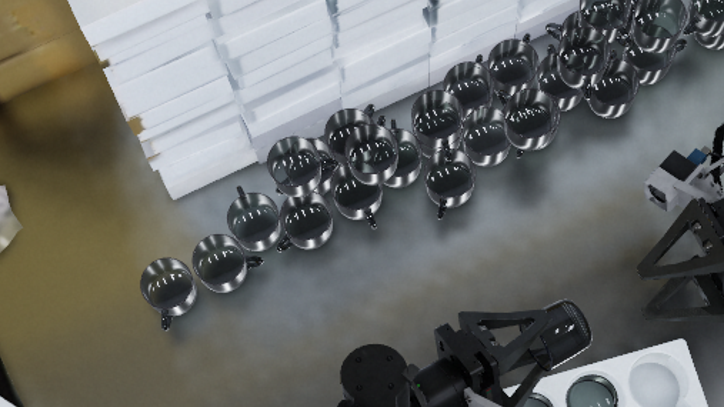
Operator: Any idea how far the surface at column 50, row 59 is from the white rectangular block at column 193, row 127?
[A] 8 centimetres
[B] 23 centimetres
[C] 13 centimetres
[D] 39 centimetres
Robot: [B]
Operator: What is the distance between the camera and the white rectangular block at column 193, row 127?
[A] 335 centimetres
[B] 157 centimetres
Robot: [B]
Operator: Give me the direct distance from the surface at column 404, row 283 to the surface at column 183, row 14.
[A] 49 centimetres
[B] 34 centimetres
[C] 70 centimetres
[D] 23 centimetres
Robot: [A]
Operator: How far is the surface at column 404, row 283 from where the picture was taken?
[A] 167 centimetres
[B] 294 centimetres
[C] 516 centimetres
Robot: [A]
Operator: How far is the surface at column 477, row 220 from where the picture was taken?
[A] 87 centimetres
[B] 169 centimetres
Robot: [B]
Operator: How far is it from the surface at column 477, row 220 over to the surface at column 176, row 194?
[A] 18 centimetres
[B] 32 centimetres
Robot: [B]
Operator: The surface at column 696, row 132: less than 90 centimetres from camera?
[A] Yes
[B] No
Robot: [B]
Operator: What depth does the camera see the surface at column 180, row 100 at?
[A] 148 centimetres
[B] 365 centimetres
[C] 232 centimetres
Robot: [A]
